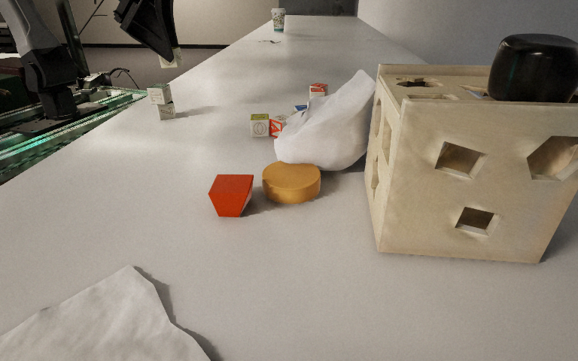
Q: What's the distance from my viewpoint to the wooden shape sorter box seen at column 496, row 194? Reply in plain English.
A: Looks like 0.252 metres.
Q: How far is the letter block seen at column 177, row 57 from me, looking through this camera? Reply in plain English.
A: I'd say 0.556 metres.
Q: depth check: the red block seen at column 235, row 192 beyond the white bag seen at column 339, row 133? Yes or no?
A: no
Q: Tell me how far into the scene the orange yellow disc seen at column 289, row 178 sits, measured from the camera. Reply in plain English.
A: Estimated at 0.370 metres.
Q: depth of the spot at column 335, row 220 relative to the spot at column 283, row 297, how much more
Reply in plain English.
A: It's 0.084 metres deeper.
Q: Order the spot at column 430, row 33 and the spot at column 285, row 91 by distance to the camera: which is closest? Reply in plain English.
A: The closer one is the spot at column 285, row 91.
